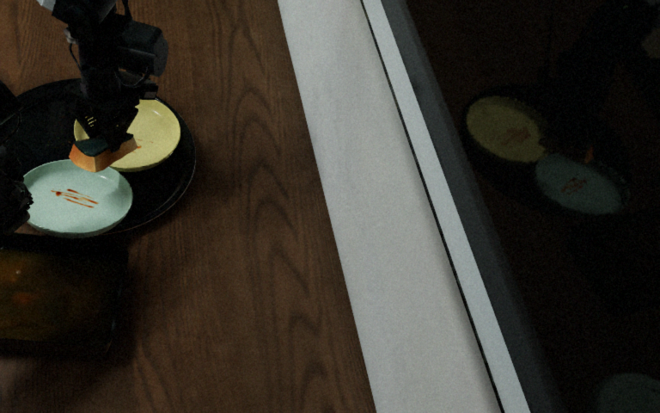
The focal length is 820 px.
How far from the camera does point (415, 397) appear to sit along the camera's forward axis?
3.520 feet

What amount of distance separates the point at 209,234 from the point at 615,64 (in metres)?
0.83

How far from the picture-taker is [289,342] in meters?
1.28

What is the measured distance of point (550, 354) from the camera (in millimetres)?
817

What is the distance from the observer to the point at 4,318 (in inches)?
47.07

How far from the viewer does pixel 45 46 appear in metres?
1.59

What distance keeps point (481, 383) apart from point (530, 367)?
0.06 m

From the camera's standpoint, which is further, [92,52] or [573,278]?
[92,52]

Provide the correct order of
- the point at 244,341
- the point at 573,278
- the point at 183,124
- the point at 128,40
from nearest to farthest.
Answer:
the point at 573,278 → the point at 128,40 → the point at 244,341 → the point at 183,124

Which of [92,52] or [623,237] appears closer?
[623,237]

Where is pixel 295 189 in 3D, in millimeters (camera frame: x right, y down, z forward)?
(-63, -30, 1478)

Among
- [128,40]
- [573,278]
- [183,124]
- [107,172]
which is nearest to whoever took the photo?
[573,278]

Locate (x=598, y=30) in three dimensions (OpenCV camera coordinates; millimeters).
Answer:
(238, -156, 723)

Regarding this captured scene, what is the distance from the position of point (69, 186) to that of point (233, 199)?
0.28 meters

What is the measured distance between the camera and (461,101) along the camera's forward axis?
1.00m

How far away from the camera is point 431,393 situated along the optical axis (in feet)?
3.34

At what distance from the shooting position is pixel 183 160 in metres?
1.47

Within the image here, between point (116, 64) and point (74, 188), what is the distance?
0.883 feet

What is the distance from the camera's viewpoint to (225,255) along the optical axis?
1.36 meters

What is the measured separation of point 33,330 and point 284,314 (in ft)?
1.24

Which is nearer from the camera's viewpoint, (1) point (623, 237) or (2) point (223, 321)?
(1) point (623, 237)

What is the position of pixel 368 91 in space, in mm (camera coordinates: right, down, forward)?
(57, -172, 1226)

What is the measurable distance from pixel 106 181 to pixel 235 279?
28.6cm
